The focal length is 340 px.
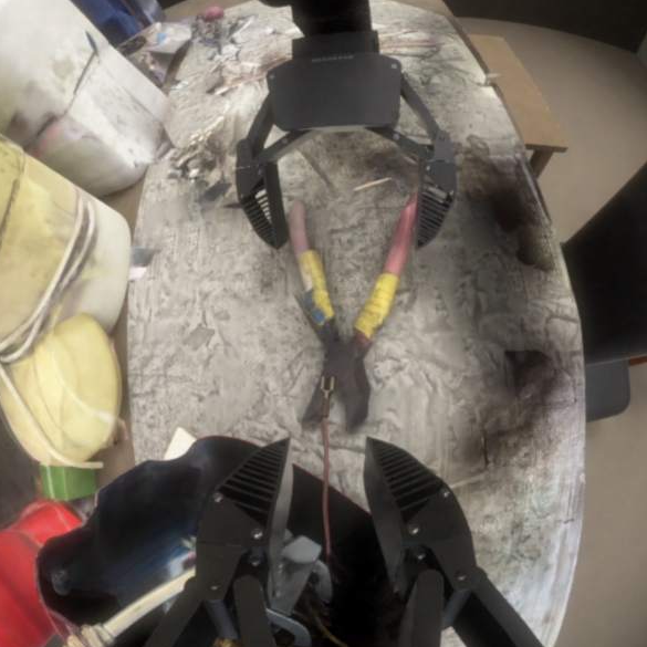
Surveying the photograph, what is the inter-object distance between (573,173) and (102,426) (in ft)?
5.088

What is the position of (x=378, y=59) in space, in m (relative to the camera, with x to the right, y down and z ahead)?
(0.033, -0.151, 0.149)

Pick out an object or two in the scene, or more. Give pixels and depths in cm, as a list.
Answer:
- pliers (357, 385): 24.8 cm
- wire (326, 390): 19.1 cm
- pale yellow rounded container (55, 330): 24.1 cm

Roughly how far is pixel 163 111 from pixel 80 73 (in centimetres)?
14.9

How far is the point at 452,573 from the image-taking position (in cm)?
6.8

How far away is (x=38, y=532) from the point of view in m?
0.199

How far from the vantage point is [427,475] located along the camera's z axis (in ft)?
0.368

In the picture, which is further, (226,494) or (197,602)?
(226,494)

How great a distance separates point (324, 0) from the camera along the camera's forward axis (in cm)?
11.3

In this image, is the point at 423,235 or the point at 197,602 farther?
the point at 423,235

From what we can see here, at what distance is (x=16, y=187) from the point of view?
6.74 inches

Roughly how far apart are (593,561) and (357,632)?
48.01 inches

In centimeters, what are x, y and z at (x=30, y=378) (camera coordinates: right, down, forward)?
(-26.8, 4.8, 22.2)

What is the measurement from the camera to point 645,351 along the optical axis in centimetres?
23.8

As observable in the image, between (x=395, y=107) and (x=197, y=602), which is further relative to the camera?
(x=395, y=107)

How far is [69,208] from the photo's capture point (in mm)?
236

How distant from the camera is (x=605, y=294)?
29.3 cm

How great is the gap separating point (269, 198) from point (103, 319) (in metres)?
0.219
